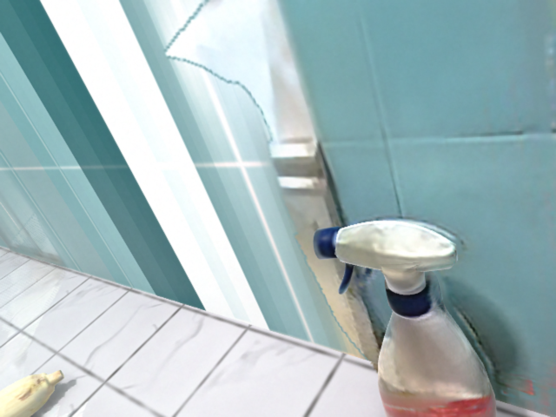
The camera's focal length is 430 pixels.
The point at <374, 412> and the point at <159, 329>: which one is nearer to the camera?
point at <374, 412>
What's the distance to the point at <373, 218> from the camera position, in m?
0.360
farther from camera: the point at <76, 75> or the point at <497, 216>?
point at <76, 75>
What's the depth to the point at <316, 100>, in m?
0.327
